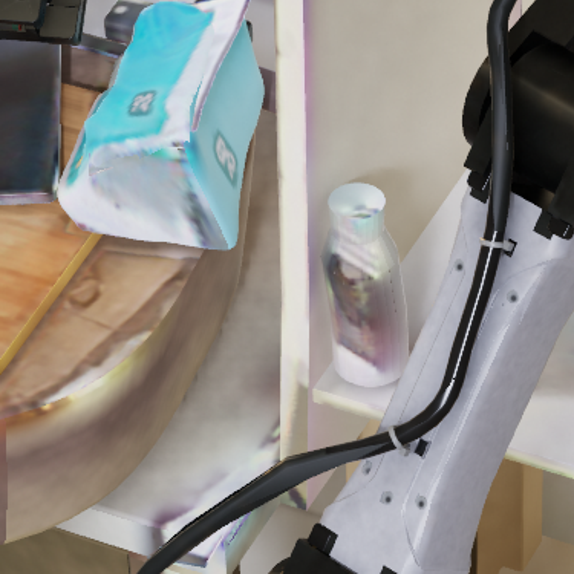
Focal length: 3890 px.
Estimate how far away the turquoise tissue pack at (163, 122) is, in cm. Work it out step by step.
Real span ≈ 14.9 cm
Edge pixels: (142, 240), (186, 3)
Apparent span = √((186 - 142)² + (240 - 3)²) = 241 px
Depth = focal length × real span / apparent span = 3890 × 14.9 / 241 = 240.5 cm
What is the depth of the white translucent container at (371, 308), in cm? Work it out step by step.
Real span ≈ 4.3 cm
Edge pixels: (330, 314), (406, 304)
Apparent span = √((406 - 330)² + (314 - 304)²) = 77 px
Depth = focal length × real span / apparent span = 3890 × 4.3 / 77 = 217.2 cm
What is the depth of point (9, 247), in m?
2.243
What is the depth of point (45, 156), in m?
2.292
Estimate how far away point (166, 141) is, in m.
2.194
